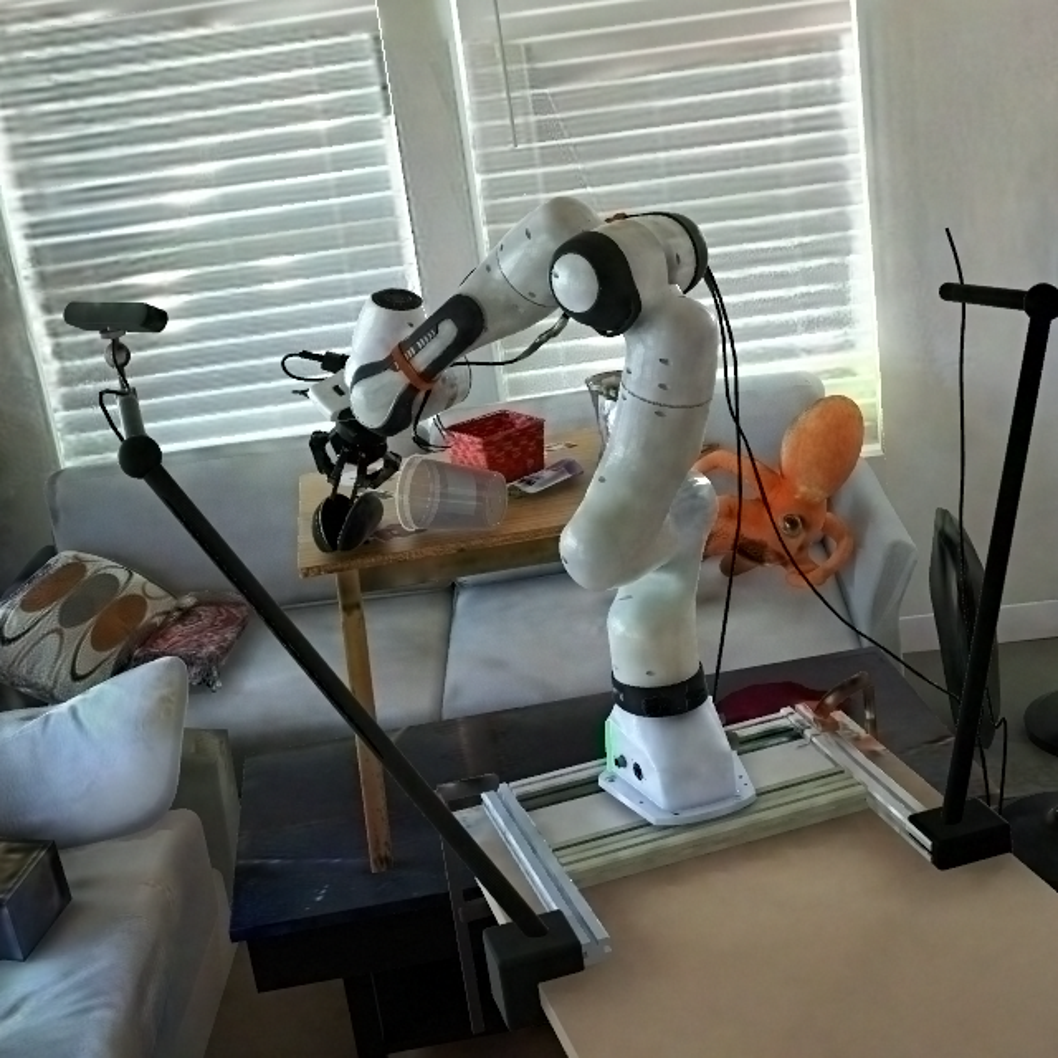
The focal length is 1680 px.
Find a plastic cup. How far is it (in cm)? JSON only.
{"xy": [437, 485], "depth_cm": 248.8}
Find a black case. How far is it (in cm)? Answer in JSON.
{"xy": [346, 521], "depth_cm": 248.1}
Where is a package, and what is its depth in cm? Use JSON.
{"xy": [569, 468], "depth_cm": 268.2}
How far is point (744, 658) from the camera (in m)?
3.39
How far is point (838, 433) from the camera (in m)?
3.38
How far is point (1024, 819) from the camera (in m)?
3.24
